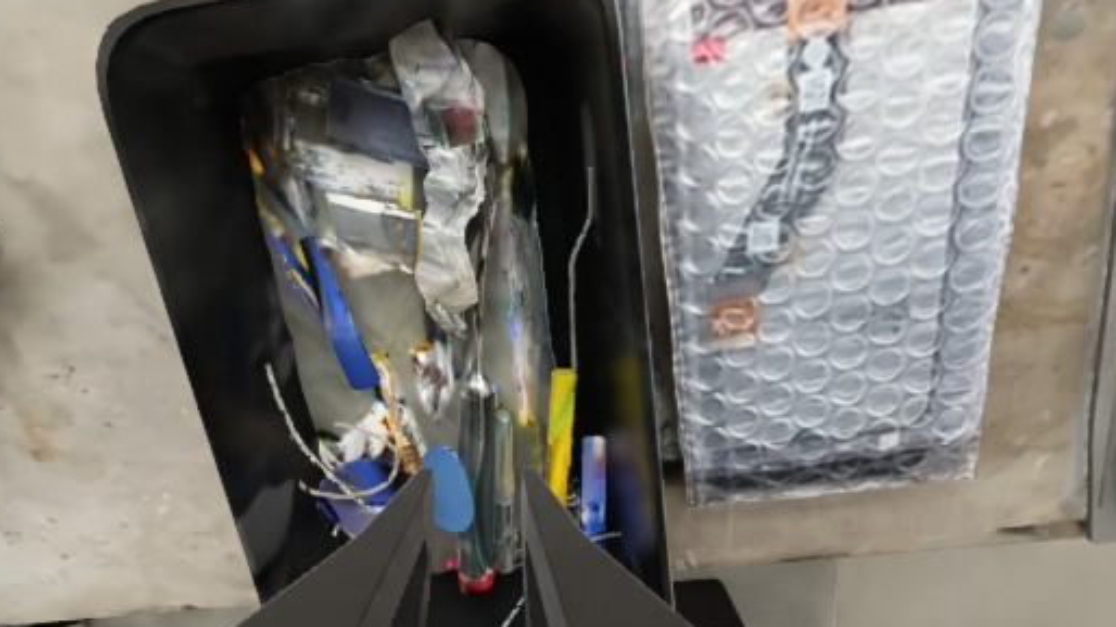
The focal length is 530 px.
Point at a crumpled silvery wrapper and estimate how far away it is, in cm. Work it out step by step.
Position in the image: (463, 129)
Edges: (432, 19), (465, 327)
Span in the image = √((465 − 432)² + (327 − 19)²) = 310 px
Real span ≈ 8.2 cm
Distance from the camera = focal length × real span ÷ span in the image = 530 × 8.2 ÷ 310 = 14.0 cm
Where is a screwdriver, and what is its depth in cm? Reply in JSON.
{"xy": [476, 463], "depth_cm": 16.5}
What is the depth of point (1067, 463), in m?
0.185
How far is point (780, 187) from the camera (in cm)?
13.9
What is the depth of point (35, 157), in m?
0.161
